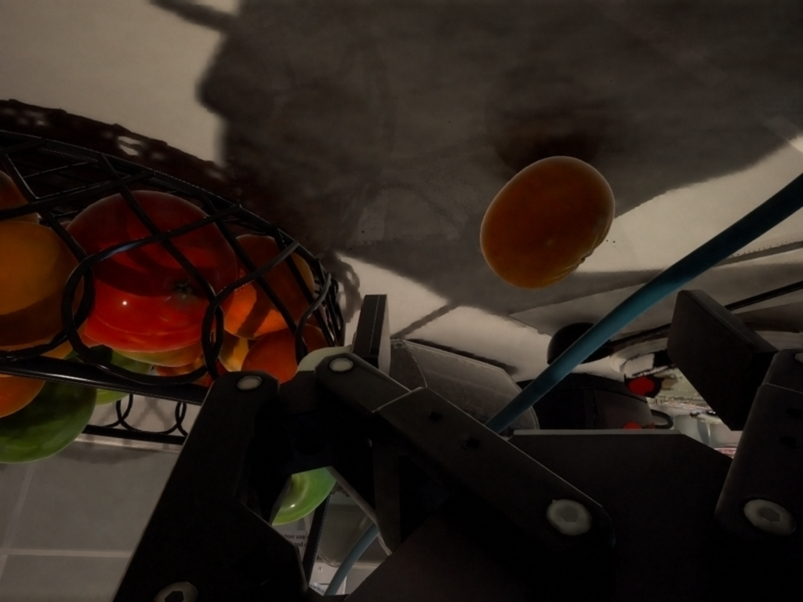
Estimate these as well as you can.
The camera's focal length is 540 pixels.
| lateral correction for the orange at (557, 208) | right |
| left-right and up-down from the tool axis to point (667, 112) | right by 53 mm, then up by 53 mm |
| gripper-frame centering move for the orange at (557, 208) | right by 15 mm, then up by 24 mm |
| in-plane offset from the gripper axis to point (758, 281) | right by 157 mm, then down by 43 mm |
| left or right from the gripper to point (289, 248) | left |
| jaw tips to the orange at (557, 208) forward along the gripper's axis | 28 mm |
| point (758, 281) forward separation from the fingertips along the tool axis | 126 mm |
